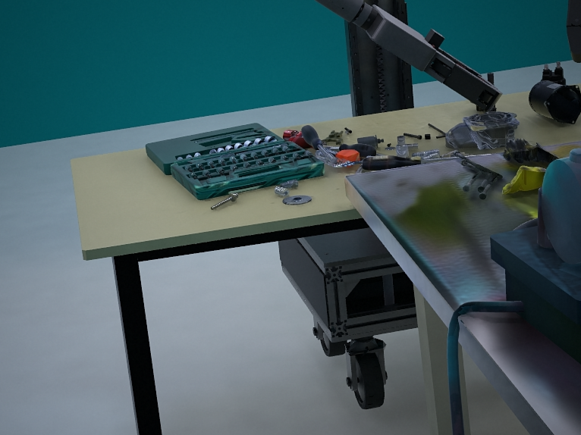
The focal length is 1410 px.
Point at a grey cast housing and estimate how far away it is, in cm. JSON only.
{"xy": [500, 133], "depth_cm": 261.0}
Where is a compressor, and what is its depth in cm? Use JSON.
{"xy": [576, 195], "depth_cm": 157.1}
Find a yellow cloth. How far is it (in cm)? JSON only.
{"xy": [523, 176], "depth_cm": 216.0}
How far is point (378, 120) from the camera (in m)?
2.918
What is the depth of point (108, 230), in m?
2.384
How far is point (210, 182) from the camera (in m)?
2.512
